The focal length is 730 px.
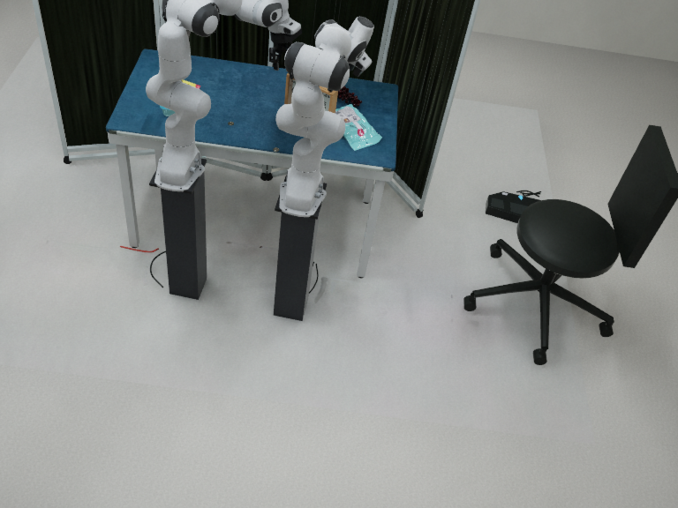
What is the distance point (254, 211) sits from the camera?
3.89 meters

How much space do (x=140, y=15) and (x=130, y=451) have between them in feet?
6.57

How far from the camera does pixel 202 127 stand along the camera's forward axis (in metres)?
3.13

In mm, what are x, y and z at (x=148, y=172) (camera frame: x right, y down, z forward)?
(-1040, -446, 4004)

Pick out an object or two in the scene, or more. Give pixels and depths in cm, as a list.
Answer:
- teal plastic bag (367, 136): 320.0 cm

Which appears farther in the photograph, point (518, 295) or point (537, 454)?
point (518, 295)

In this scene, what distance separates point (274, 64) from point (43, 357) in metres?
1.59

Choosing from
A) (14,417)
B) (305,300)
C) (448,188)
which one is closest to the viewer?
(14,417)

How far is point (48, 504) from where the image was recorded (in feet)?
8.92

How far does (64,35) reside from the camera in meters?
3.44

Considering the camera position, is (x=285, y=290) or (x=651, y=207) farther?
(x=285, y=290)

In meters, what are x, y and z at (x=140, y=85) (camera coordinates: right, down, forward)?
(-0.888, -0.754, 3.283)

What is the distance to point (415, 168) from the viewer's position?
389.3 centimetres

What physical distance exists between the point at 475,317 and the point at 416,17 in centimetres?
146.9

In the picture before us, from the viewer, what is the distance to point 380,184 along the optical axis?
3.20 metres

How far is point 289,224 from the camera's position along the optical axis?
2.99 metres

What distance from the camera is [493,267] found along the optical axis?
12.512ft

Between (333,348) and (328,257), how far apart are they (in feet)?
1.86
